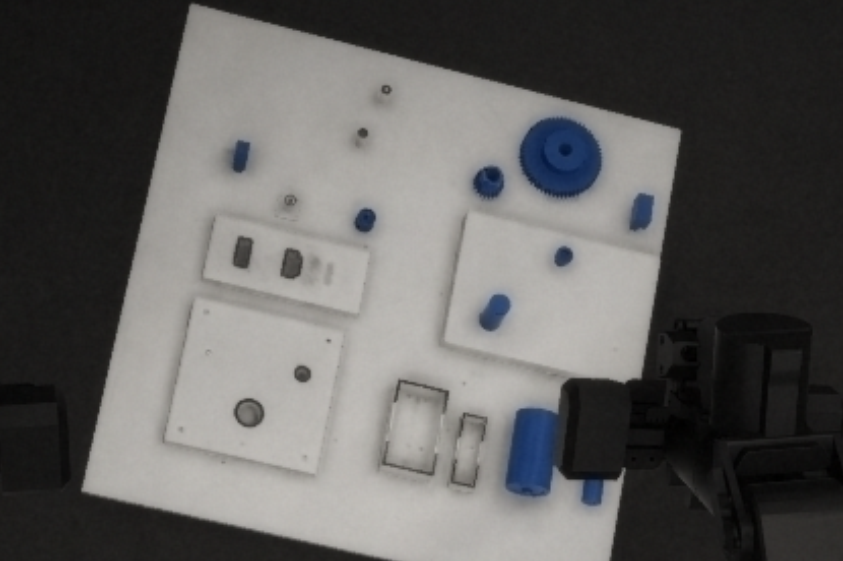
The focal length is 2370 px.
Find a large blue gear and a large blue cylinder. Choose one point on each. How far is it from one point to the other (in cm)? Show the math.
Large blue gear: pixel (565, 173), depth ≈ 178.1 cm
Large blue cylinder: pixel (535, 448), depth ≈ 171.2 cm
Difference across the image ≈ 21.3 cm
Depth difference = 178.1 - 171.2 = 6.9 cm
Total distance = √(difference across the image² + depth difference²) = √(21.3² + 6.9²) = 22.4 cm
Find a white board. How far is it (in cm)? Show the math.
Location: (277, 346)
Edges: (136, 248), (643, 361)
Apparent span = √((643 - 136)² + (361 - 248)²) = 519 px
Real span ≈ 38.1 cm
Depth = focal length · real span / apparent span = 2370 · 38.1 / 519 = 174.0 cm
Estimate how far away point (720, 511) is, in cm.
135.3
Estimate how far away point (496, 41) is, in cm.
181.2
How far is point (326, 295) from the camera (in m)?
1.727
